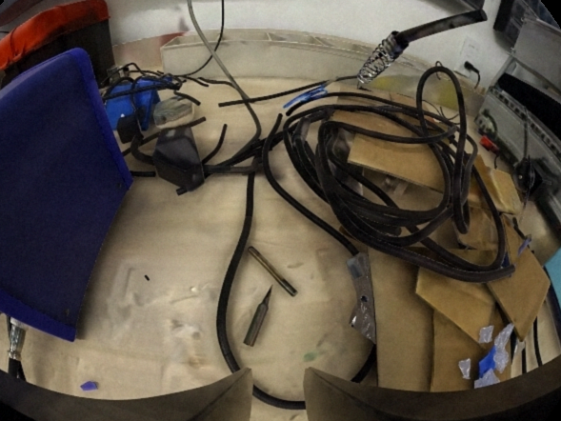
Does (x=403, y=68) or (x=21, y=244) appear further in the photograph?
(x=403, y=68)

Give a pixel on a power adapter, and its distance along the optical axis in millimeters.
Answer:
(184, 154), 188 millimeters

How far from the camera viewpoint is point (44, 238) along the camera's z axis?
3.37 inches

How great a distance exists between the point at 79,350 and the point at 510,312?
29.0 centimetres

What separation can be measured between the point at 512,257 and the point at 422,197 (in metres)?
0.123

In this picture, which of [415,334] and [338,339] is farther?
[338,339]

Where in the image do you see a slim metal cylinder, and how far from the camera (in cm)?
[270, 269], 15.5 cm

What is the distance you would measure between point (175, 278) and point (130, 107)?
243mm

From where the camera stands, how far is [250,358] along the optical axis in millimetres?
121

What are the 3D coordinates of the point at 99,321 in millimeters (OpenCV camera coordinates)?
(-125, 77, 117)

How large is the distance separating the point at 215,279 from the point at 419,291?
130 mm

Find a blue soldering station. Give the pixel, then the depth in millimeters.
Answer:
(38, 161), 78 millimeters

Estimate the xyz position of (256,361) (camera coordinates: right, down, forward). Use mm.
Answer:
(-14, 90, 120)

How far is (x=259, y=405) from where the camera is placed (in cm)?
10.3

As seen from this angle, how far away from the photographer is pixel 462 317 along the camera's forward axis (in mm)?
102

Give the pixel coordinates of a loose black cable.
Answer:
[239,248]

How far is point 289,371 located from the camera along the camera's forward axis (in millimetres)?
118

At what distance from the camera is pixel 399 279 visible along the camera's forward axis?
13.0 centimetres

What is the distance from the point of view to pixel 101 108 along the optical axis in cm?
12.6

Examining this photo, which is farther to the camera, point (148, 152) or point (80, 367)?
point (148, 152)

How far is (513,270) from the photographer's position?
0.097 meters
